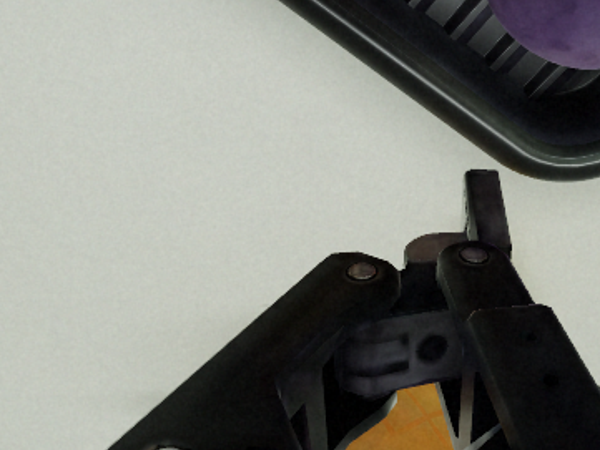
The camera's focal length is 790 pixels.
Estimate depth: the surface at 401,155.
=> From the lens, the surface at 401,155 is about 28.3 centimetres away.
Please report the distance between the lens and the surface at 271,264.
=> The depth at the surface at 271,264 is 32.1 centimetres.
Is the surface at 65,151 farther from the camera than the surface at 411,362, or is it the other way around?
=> Measured from the camera, the farther of the surface at 65,151 and the surface at 411,362 is the surface at 65,151.
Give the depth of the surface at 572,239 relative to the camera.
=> From the look of it, the surface at 572,239 is 29.3 centimetres from the camera.
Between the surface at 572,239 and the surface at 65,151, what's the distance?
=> The distance from the surface at 572,239 to the surface at 65,151 is 19.4 centimetres.
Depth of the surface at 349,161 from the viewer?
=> From the viewpoint of this photo, the surface at 349,161 is 28.8 centimetres away.
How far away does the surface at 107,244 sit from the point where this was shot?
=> Measured from the camera, the surface at 107,244 is 32.7 centimetres away.
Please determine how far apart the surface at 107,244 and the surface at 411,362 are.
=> The distance separating the surface at 107,244 and the surface at 411,362 is roughly 22.2 centimetres.
